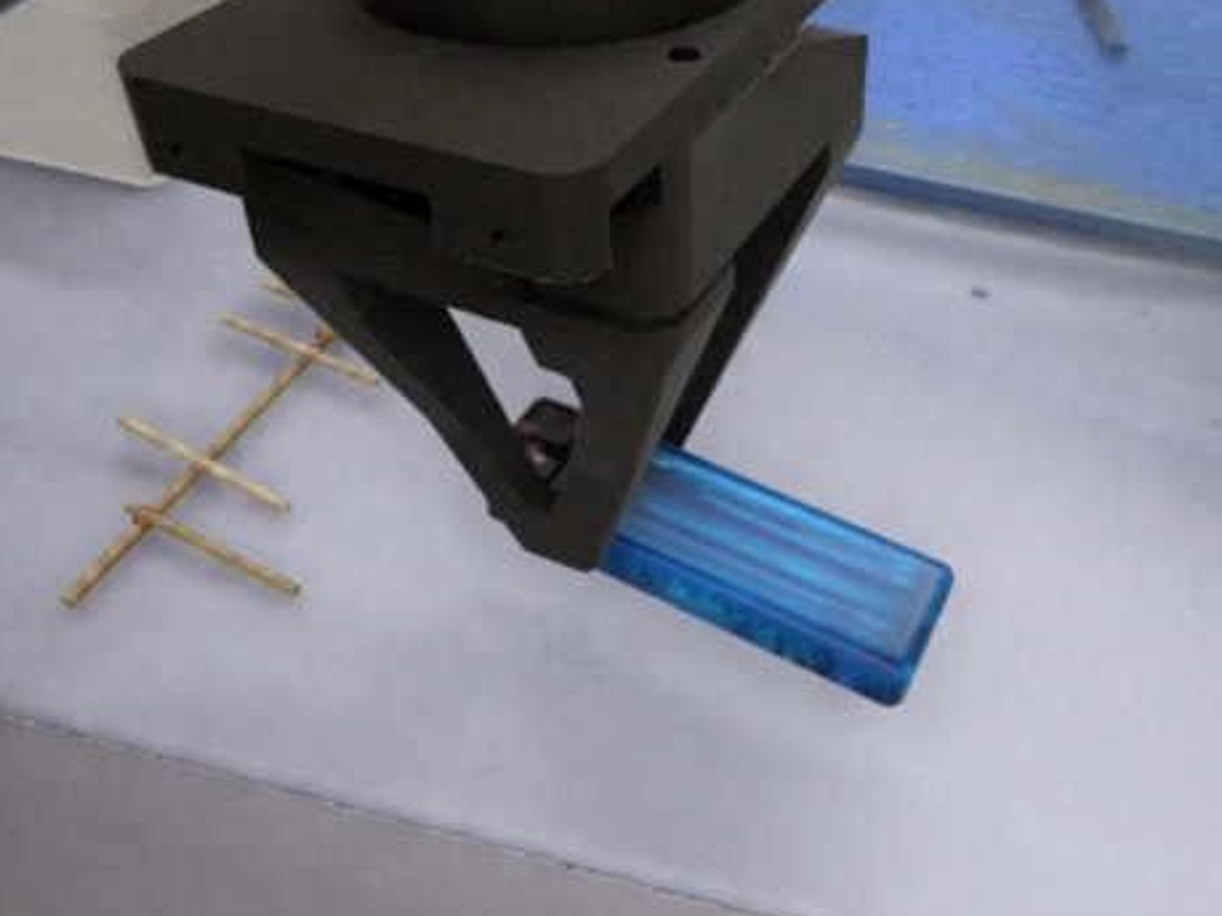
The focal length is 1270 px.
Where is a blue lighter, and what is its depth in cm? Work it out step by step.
Pixel: (792, 589)
Opposite edges: (746, 641), (809, 506)
Size in pixels = sqrt((809 - 746)^2 + (641 - 506)^2) = 149 px
Physical size ≈ 2.7 cm
Distance from the camera = focal length * physical size / size in pixels = 1270 * 2.7 / 149 = 23.0 cm
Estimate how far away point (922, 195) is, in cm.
35.3
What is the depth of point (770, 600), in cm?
21.1
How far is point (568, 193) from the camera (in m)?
0.13
